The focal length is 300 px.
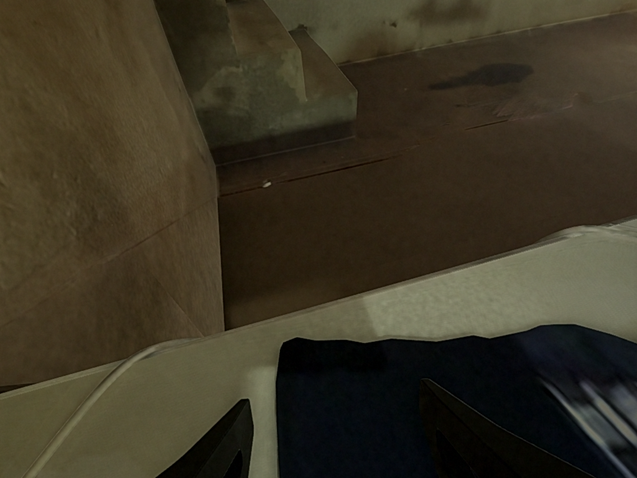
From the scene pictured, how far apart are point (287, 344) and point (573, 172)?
1.848 m

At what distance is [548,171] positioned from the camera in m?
1.469

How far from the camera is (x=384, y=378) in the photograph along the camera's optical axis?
14.2cm

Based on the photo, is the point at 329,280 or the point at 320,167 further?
the point at 320,167

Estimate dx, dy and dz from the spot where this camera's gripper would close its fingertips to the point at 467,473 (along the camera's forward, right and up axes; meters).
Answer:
(-0.022, 0.035, -0.007)

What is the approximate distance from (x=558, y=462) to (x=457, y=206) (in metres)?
1.420

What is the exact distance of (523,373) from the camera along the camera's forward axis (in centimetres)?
14.0

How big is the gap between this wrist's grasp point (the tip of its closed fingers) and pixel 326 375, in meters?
0.041

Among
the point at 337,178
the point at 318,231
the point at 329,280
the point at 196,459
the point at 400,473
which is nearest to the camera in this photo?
the point at 196,459

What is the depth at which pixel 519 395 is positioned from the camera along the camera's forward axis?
0.439ft

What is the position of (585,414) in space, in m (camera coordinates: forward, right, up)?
(0.127, 0.113, -0.075)

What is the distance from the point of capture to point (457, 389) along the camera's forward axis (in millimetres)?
137

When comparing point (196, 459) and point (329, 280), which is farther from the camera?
point (329, 280)

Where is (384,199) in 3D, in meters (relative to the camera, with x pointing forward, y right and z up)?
(1.400, 0.310, 0.185)

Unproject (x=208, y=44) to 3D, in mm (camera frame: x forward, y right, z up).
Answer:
(1257, -464, 817)

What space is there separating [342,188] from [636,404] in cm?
137.9

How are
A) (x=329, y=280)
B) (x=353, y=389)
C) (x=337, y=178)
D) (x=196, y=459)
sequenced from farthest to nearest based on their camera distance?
(x=337, y=178)
(x=329, y=280)
(x=353, y=389)
(x=196, y=459)

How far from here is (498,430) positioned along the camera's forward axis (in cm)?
6.7

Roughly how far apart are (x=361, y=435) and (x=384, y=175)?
1489 millimetres

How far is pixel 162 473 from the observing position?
0.213ft

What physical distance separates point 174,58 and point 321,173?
810 millimetres

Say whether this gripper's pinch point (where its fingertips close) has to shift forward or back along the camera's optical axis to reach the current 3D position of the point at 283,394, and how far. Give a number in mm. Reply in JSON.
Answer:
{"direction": "forward", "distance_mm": 36}

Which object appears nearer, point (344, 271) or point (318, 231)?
point (344, 271)

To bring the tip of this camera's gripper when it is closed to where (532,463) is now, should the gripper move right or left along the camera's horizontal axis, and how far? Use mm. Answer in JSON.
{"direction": "right", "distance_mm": 34}

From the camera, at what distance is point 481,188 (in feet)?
4.630

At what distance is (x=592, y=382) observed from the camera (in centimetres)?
13.5

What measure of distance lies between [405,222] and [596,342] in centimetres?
117.7
